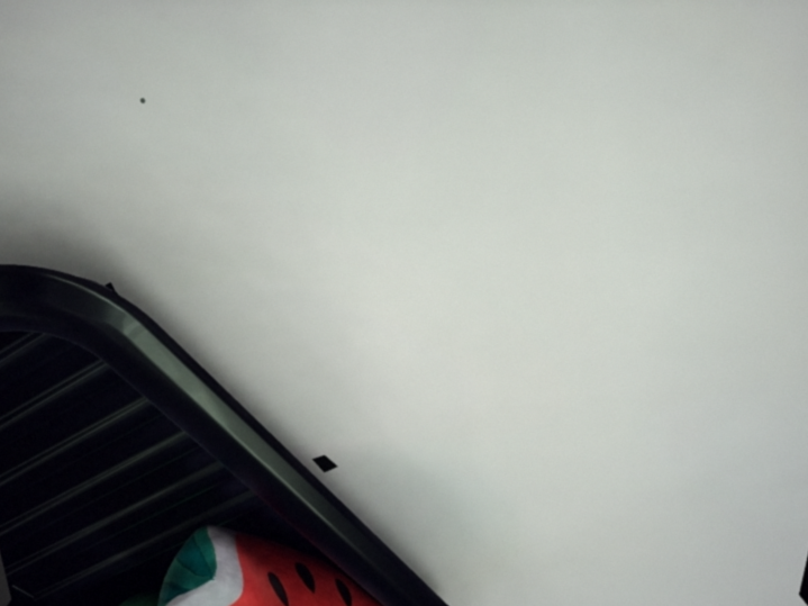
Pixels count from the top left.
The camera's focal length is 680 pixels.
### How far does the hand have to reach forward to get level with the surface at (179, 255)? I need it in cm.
Something like 11.0 centimetres.

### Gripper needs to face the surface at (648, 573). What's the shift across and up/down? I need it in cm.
Roughly 10.5 centimetres right and 15.6 centimetres down.

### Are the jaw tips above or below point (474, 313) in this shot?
The jaw tips appear below point (474, 313) in the shot.

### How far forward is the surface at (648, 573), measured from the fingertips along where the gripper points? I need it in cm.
Still 16.9 centimetres.

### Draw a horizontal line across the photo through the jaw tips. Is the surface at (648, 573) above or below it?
In the photo, the surface at (648, 573) is below the jaw tips.

